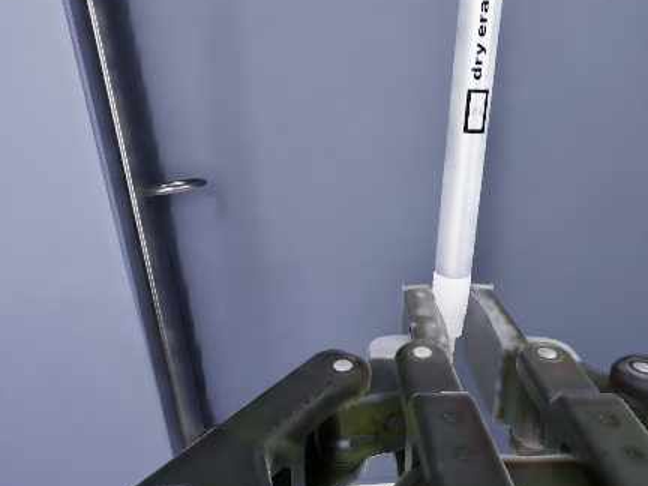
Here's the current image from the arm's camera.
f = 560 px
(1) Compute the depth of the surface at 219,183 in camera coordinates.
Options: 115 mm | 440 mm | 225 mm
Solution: 225 mm
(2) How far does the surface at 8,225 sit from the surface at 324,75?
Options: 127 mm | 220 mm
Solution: 127 mm
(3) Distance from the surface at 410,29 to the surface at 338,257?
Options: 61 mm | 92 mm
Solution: 92 mm
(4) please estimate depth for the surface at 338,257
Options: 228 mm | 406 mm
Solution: 228 mm
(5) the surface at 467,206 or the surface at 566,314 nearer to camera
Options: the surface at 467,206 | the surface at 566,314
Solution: the surface at 467,206
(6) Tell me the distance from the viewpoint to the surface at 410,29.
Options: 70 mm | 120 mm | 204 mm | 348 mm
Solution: 204 mm
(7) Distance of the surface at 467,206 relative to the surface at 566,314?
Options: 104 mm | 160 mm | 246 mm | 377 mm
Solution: 104 mm
